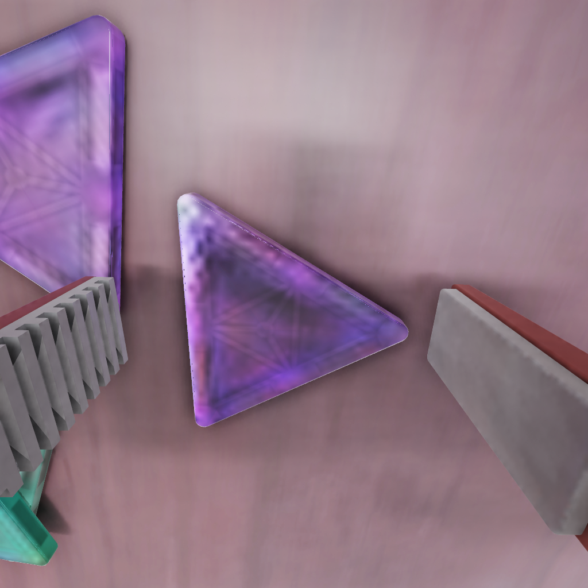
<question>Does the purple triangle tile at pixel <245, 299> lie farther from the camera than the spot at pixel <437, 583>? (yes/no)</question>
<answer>no</answer>
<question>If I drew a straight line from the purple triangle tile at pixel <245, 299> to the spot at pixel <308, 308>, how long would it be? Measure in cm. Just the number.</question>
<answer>1.7</answer>
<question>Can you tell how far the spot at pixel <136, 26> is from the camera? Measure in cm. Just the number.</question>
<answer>7.2</answer>
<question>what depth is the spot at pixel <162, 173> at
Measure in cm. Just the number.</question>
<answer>8.3</answer>
